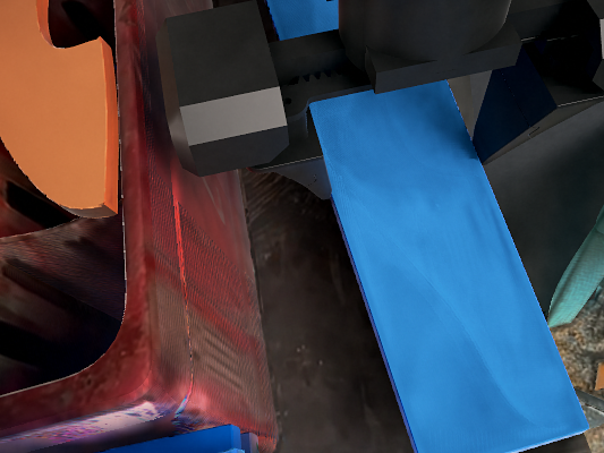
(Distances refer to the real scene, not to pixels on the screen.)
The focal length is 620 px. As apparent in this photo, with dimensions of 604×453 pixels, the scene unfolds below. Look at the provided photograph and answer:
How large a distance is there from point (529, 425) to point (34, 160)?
8.33 inches

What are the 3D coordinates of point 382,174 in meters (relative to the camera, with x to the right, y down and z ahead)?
(0.038, -0.025, 0.297)

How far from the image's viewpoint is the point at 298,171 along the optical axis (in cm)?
23.8

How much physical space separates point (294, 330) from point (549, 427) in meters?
0.123

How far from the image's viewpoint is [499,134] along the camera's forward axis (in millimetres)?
276

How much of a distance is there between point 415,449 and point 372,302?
0.198 feet

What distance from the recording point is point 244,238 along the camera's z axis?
12.96 inches

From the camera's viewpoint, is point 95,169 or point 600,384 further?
point 600,384

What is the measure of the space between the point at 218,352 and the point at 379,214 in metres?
0.098

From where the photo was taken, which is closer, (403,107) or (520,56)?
(520,56)

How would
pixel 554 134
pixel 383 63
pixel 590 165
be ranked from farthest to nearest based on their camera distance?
pixel 590 165 > pixel 554 134 > pixel 383 63

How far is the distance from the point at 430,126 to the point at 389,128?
0.79 inches

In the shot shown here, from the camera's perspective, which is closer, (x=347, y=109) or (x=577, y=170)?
(x=347, y=109)

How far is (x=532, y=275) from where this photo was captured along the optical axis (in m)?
0.786

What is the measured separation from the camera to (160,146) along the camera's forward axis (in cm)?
24.1

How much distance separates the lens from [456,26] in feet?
0.619

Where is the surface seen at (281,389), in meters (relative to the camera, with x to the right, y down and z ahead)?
(-0.010, 0.078, 0.297)

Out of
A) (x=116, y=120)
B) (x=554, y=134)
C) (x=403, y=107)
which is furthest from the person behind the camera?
(x=554, y=134)

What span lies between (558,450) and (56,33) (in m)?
0.304

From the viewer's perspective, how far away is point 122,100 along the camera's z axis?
23.9cm

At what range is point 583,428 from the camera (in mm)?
235

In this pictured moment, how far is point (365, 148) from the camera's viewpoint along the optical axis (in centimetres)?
30.6

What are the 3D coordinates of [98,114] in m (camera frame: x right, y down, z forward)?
(-0.076, -0.042, 0.230)
